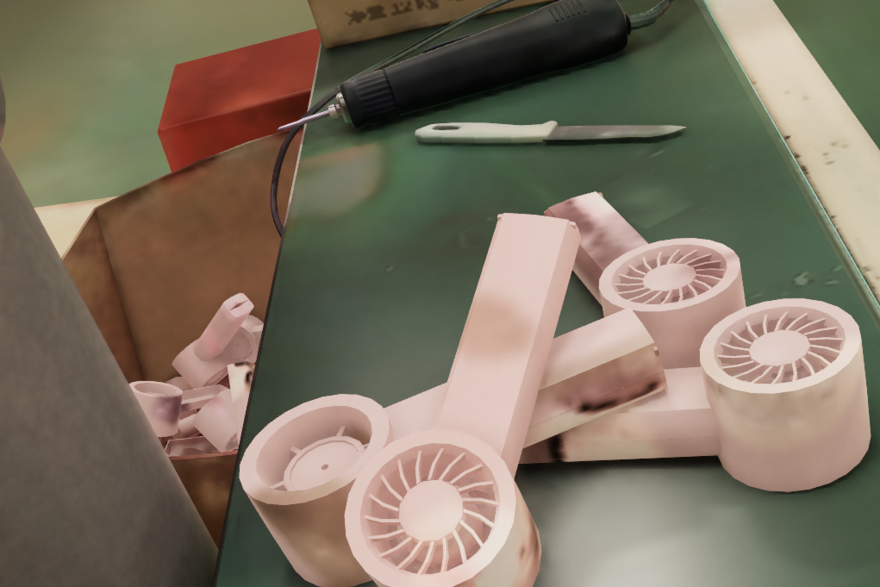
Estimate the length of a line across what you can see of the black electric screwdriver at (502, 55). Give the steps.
Physical span: about 24.8 cm
Opposite edges: (279, 130), (627, 14)
Span in pixels = sqrt((627 - 279)^2 + (130 - 14)^2) = 367 px
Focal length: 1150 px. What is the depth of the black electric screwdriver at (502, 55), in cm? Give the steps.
Depth = focal length * physical span / span in pixels = 1150 * 24.8 / 367 = 77.7 cm
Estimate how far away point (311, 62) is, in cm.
183.5
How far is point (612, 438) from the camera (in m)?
0.458
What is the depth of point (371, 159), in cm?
74.9
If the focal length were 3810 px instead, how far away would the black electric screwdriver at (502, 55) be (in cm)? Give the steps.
Depth = focal length * physical span / span in pixels = 3810 * 24.8 / 367 = 257.5 cm
